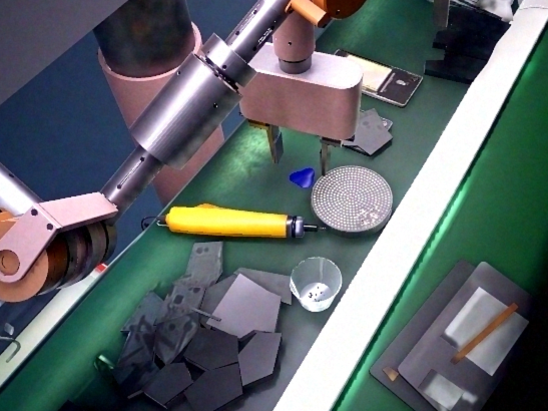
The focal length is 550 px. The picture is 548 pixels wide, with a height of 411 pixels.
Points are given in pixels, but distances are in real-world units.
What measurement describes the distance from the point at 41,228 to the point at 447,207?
1.861 ft

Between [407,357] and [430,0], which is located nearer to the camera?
[407,357]

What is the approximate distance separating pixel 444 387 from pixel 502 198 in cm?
29.7

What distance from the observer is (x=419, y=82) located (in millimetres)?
912

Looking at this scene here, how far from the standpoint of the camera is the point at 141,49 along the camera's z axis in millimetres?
851

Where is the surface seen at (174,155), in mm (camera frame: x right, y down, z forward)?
(-87, -43, 483)

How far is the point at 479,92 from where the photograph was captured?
88.8cm

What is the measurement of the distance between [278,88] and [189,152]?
0.156 metres

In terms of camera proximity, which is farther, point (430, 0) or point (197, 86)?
point (430, 0)

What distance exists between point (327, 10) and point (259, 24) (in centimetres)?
6.0

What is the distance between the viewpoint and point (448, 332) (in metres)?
0.674

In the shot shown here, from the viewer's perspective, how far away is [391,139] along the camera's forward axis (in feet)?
2.776

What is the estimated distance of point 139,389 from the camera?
0.653 m

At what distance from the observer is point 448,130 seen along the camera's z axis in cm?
84.7

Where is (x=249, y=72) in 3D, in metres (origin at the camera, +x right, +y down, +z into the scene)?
(-0.021, -0.115, 0.475)

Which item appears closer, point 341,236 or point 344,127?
point 344,127

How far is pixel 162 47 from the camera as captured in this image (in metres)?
0.861
